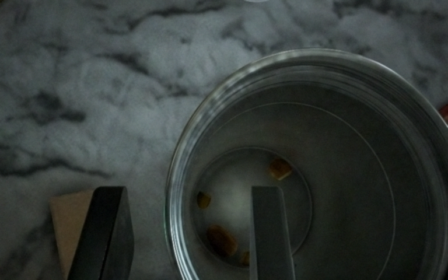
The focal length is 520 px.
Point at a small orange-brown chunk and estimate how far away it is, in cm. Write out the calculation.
Location: (282, 171)
Opposite edges: (271, 161), (286, 176)
Size in the image = √((286 - 271)² + (176 - 161)²) = 21 px
Real size ≈ 1.1 cm
Distance from the camera = focal length × real size / size in the image = 520 × 1.1 / 21 = 27.2 cm
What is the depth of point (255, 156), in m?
0.275
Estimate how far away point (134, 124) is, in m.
0.270
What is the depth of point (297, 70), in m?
0.169
